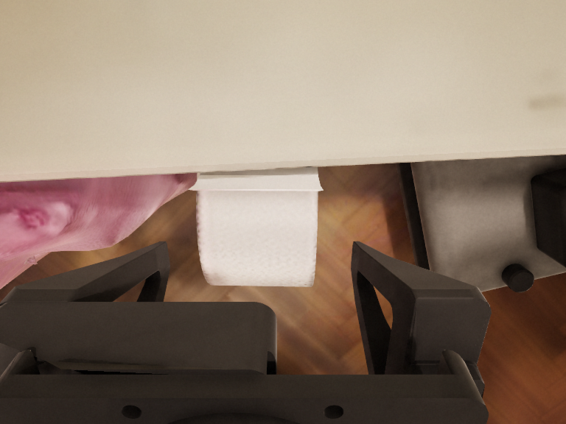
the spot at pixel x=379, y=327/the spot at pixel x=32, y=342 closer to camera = the spot at pixel x=32, y=342
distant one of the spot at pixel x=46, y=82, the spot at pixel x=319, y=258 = the spot at pixel x=319, y=258
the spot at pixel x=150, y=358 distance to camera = 94 mm
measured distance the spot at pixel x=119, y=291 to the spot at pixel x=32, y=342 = 38 mm
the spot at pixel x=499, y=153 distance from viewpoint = 140 mm
